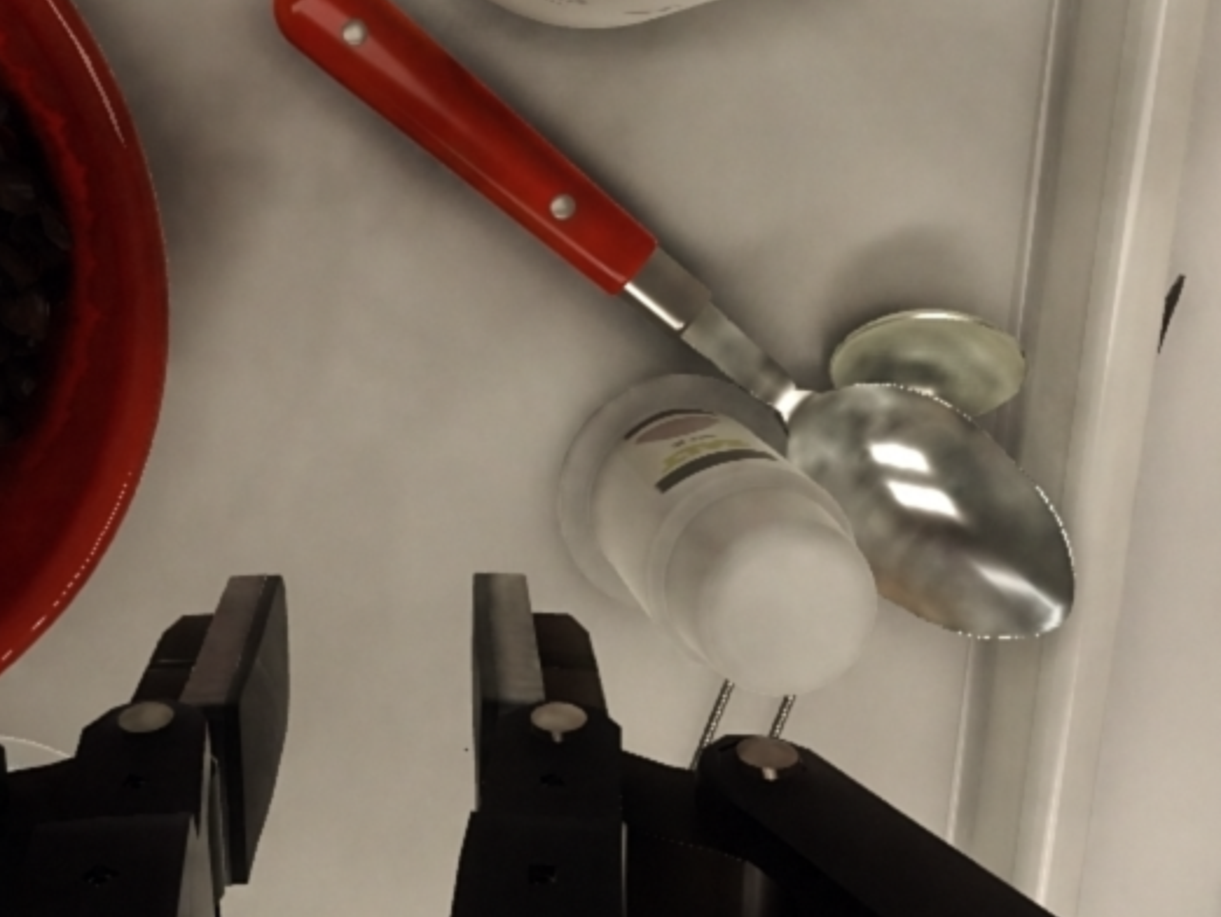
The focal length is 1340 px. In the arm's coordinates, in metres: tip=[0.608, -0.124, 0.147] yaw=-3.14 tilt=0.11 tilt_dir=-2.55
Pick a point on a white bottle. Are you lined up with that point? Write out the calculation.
White bottle: pixel (700, 534)
Where the gripper would land: (357, 458)
Gap right in the picture ≈ 0.055 m
Gap up in the picture ≈ 0.001 m
Picture right, in the arm's axes = (cos(yaw), sin(yaw)) = (cos(-3.14), sin(-3.14)) = (-1.000, -0.002)
Picture up, in the arm's axes = (-sin(yaw), cos(yaw)) = (0.002, -1.000)
Move = gap right * picture right + gap up * picture up = 0.055 * (-1.000, -0.002) + 0.001 * (0.002, -1.000) = (-0.055, -0.001) m
Goal = tip + move = (0.608, -0.124) + (-0.055, -0.001) = (0.553, -0.125) m
Length of the move = sqrt((-0.055)^2 + (-0.001)^2) = 0.055 m
Lined up (within 0.02 m)? 0.055 >= 0.02, so no
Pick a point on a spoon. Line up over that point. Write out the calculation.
Spoon: pixel (861, 445)
Where the gripper would land: (357, 458)
Gap right in the picture ≈ 0.104 m
Gap up in the picture ≈ 0.002 m
Picture right, in the arm's axes = (cos(yaw), sin(yaw)) = (cos(-3.14), sin(-3.14)) = (-1.000, -0.002)
Picture up, in the arm's axes = (-sin(yaw), cos(yaw)) = (0.002, -1.000)
Move = gap right * picture right + gap up * picture up = 0.104 * (-1.000, -0.002) + 0.002 * (0.002, -1.000) = (-0.104, -0.002) m
Goal = tip + move = (0.608, -0.124) + (-0.104, -0.002) = (0.504, -0.126) m
Length of the move = sqrt((-0.104)^2 + (-0.002)^2) = 0.104 m
Lined up already (within 0.02 m)? 0.104 >= 0.02, so no
